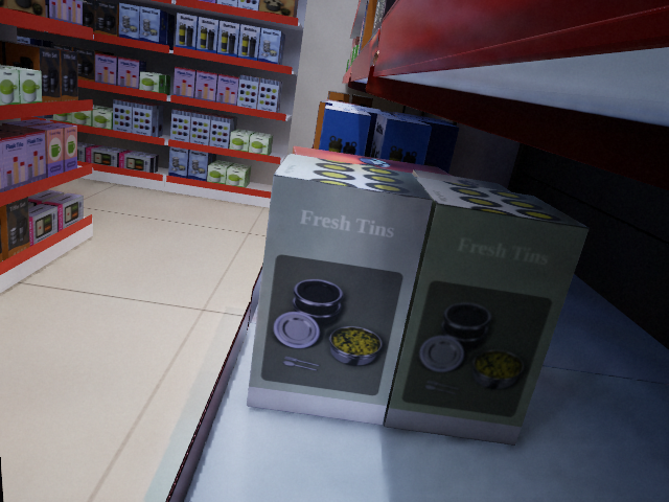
From where the picture was taken, the spot at pixel (579, 356) is about 679 millimetres away.
Seen from the camera, the spot at pixel (512, 384) lies at a depth of 449 millimetres.
From the look of it, the spot at pixel (405, 486) is 400 millimetres from the camera.
Of the spot at pixel (651, 237) and the spot at pixel (388, 263), the one farther from the camera is the spot at pixel (651, 237).
Along the camera's viewing axis, the spot at pixel (584, 44) is 71 millimetres out.
Measured from the camera, the spot at pixel (433, 89) is 521 millimetres away.
The vector from the spot at pixel (405, 486) to the spot at pixel (388, 263) has a length of 182 millimetres.
The spot at pixel (512, 384) lies at a distance from the spot at pixel (579, 356) of about 289 millimetres.
